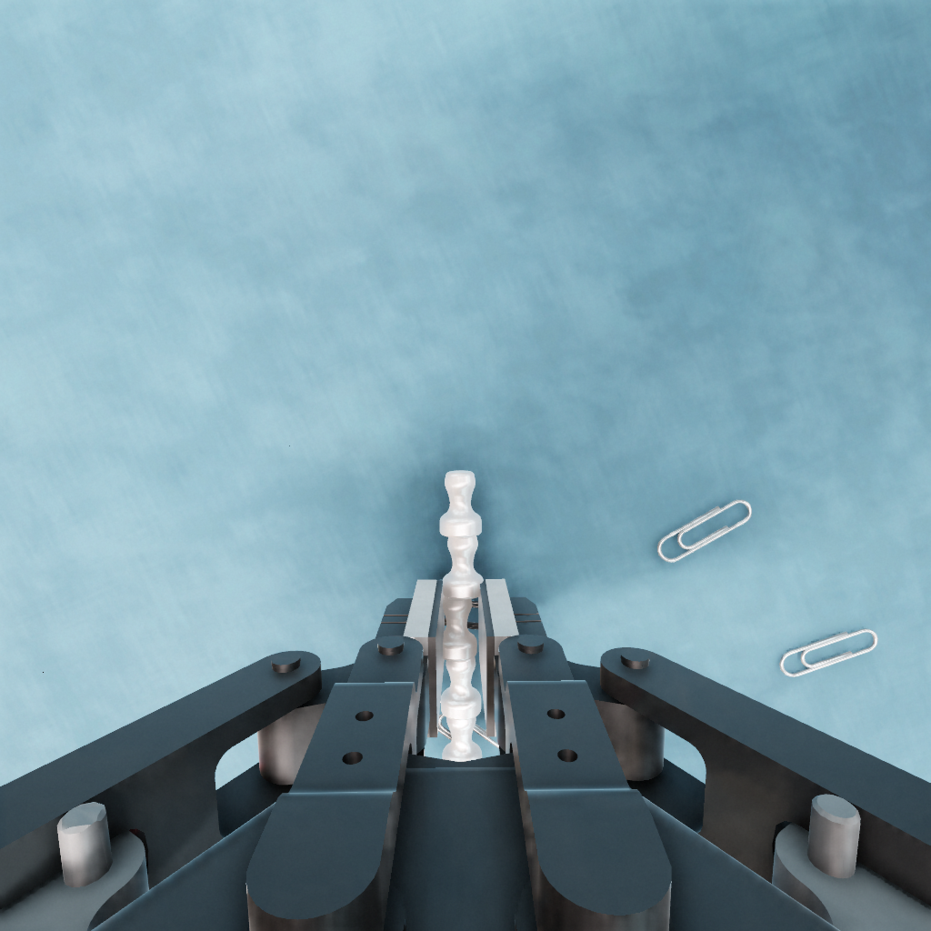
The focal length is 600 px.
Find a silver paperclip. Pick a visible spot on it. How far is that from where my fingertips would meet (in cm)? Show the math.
Where the fingertips would meet: at (461, 626), depth: about 15.1 cm
Silver paperclip: at (689, 527), depth: about 16.5 cm
Forward = object depth - fingertip depth = 16.5 - 15.1 = 1.4 cm
Right of the fingertips: about 6.3 cm
Down from the fingertips: about -2.3 cm
Straight-line distance = sqrt(forward^2 + right^2 + down^2) = sqrt(1.4^2 + 6.3^2 + (-2.3)^2) = 6.9 cm
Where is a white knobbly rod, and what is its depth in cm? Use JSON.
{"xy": [463, 666], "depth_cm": 15.1}
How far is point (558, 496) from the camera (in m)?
0.166
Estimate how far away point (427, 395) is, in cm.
16.3
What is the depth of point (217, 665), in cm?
17.2
